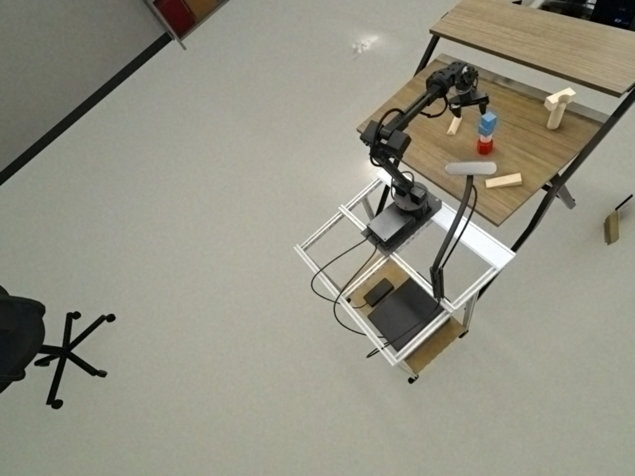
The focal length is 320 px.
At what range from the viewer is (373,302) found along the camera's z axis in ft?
4.746

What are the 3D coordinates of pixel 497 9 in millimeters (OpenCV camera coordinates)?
(602, -766, 1071)

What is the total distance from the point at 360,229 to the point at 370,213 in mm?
214

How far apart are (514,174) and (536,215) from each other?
0.839 ft

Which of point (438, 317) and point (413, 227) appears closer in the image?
point (438, 317)

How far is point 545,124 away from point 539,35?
26.4cm

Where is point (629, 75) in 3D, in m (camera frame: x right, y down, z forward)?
(0.793, -0.413, 0.812)

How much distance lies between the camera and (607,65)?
0.846 metres

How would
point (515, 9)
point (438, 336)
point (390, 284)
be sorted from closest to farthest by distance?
point (515, 9), point (438, 336), point (390, 284)

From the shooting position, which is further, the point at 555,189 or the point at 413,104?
the point at 555,189

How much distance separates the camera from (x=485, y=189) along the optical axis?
95.5 centimetres

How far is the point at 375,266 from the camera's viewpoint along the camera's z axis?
39.89 inches

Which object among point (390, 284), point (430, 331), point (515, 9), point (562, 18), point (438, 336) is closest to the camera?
point (430, 331)

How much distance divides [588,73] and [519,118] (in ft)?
0.628

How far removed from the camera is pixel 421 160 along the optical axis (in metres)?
1.076

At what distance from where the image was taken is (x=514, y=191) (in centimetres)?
92.3

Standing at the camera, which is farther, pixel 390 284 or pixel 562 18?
pixel 390 284

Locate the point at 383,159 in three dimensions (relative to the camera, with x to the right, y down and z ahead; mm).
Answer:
(148, -176, 720)

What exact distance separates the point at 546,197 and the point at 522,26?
1.775 feet

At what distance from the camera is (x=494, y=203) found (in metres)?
0.928

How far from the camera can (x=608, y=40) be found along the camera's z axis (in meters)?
0.876

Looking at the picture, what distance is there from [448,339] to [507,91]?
0.943 meters

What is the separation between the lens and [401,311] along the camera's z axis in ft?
3.707
